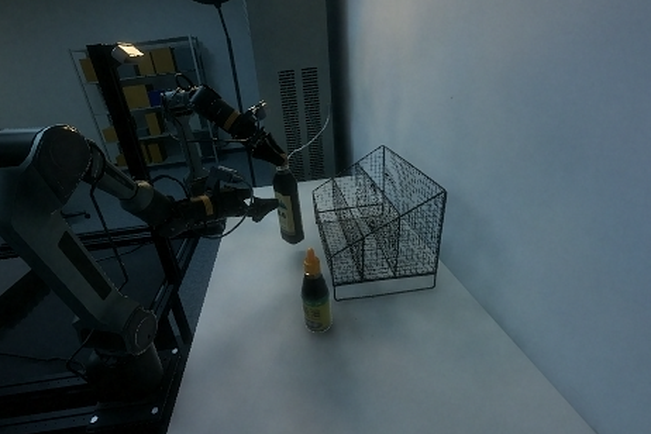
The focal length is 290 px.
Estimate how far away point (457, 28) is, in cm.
55.3
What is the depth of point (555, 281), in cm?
41.4
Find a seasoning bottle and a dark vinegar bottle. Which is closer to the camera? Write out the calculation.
Seasoning bottle: at (316, 285), depth ≈ 53.8 cm
Dark vinegar bottle: at (290, 213), depth ≈ 75.2 cm
Depths: 53.8 < 75.2
Closer to the camera: seasoning bottle
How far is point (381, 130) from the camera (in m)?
1.029
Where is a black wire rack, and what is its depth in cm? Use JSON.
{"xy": [374, 186], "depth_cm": 74.0}
